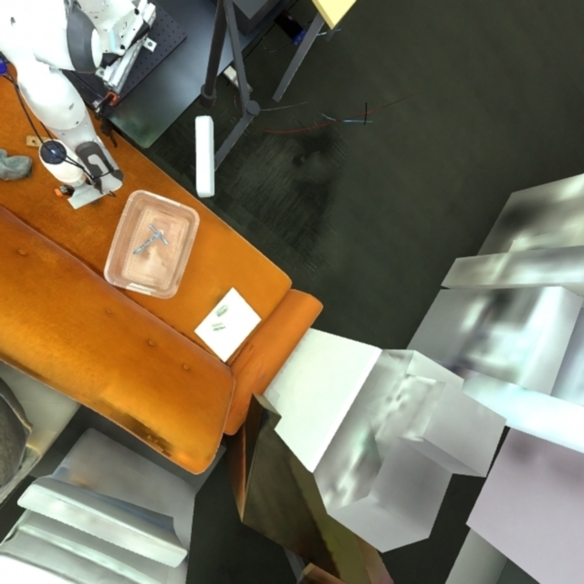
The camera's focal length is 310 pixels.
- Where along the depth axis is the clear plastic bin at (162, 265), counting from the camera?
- about 1.42 meters
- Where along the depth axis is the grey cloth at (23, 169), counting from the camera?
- about 1.21 meters
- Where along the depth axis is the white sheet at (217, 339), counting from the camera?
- about 1.53 meters
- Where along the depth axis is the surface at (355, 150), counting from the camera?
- about 2.29 meters
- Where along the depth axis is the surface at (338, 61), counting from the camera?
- about 2.24 meters
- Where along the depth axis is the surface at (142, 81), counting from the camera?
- about 1.12 meters
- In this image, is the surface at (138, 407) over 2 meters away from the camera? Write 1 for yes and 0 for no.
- 0
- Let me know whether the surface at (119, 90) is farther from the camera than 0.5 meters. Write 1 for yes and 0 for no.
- 1
